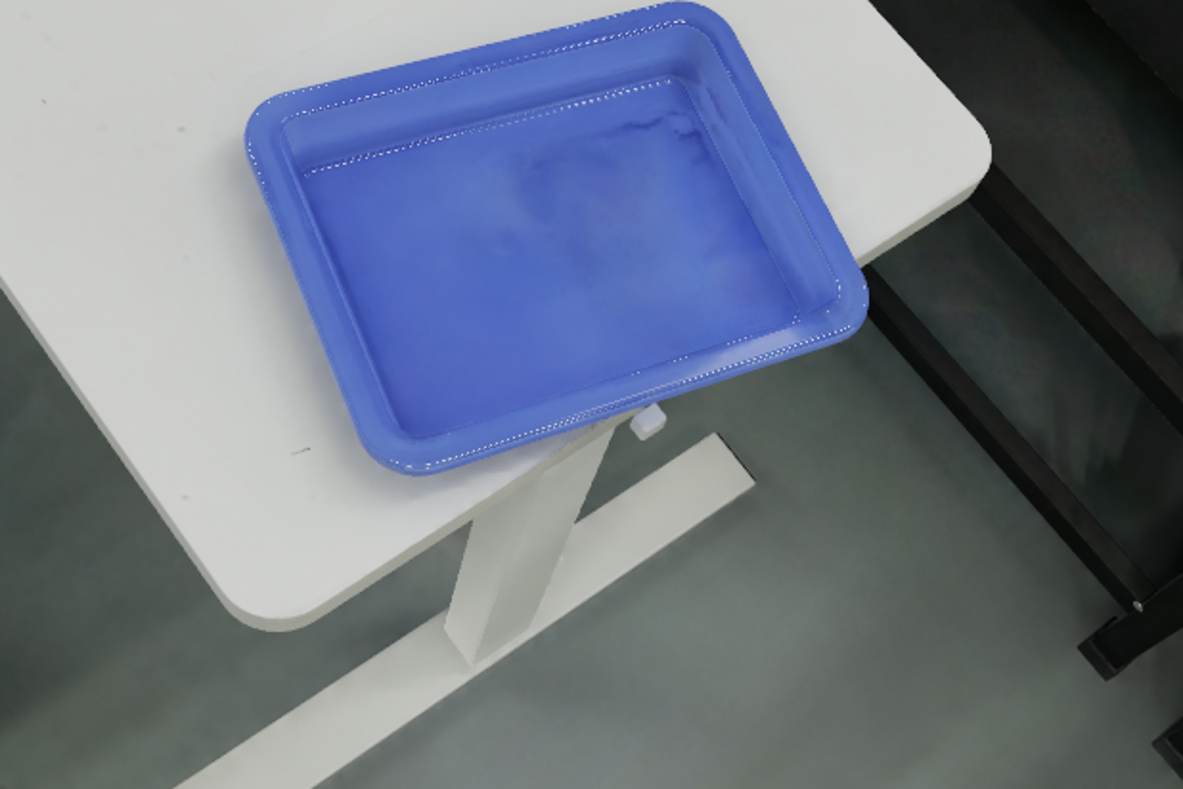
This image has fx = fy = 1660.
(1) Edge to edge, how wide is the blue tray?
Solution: That'd be about 0.323 m.
